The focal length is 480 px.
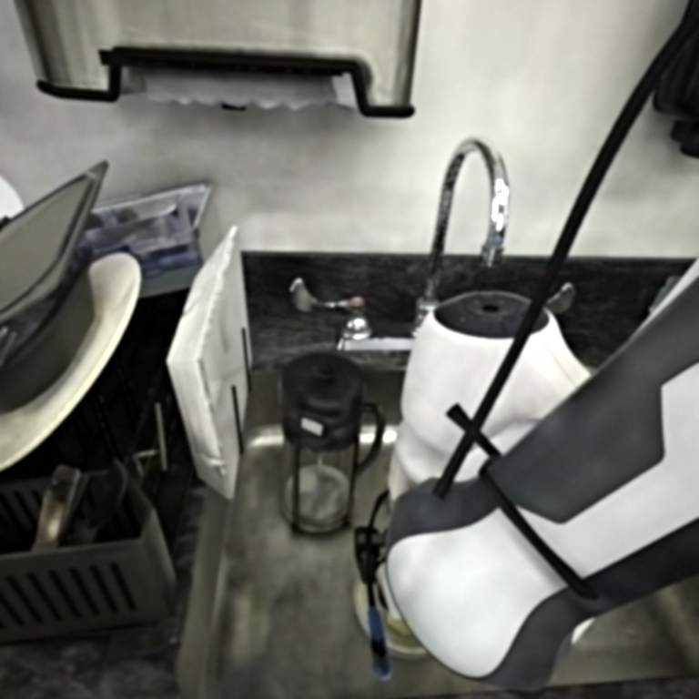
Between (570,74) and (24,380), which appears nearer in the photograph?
(24,380)

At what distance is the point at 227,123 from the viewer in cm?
60.1

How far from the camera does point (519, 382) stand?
0.891 ft

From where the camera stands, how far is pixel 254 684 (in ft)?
1.546

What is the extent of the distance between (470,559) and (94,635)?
320mm

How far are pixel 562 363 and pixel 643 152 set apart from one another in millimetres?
558

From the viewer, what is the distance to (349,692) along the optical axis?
0.470 m

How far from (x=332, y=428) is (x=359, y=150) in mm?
370

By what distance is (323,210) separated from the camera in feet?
2.218

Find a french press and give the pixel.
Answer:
(319, 471)

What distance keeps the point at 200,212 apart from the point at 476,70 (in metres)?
0.376

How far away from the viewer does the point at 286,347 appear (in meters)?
0.686

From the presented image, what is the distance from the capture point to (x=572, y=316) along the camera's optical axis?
0.794m

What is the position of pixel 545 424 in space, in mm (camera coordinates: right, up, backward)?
(67, -26, -163)

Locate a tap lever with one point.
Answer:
[298, 288]

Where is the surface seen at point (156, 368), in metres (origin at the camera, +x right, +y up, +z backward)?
(-0.247, -0.024, -0.614)

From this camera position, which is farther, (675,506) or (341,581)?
(341,581)

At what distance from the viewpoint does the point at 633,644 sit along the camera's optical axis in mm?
520

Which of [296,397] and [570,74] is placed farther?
[570,74]
